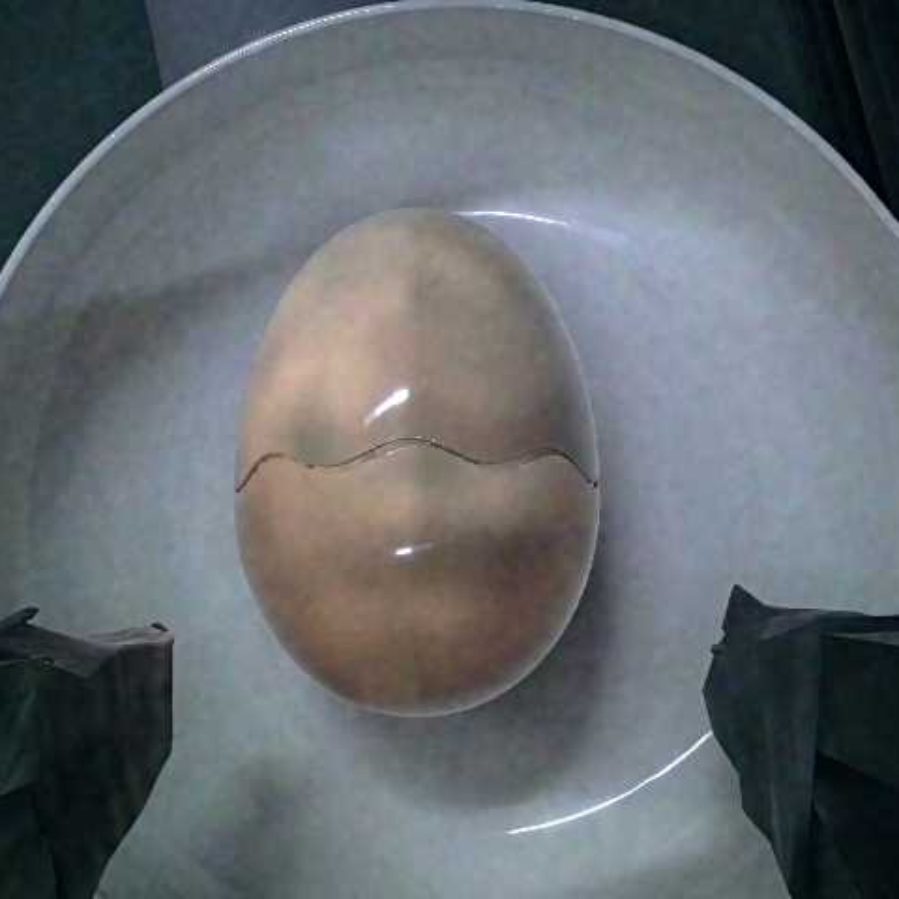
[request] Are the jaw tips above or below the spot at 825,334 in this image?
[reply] below
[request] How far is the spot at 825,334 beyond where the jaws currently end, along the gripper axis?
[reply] 3.6 cm
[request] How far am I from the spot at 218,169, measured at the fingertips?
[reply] 7.0 cm
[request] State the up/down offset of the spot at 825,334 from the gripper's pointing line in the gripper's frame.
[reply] 2.7 cm up
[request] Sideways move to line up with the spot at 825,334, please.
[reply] 4.9 cm to the right
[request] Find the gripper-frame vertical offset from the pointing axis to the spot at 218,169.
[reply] 4.8 cm up
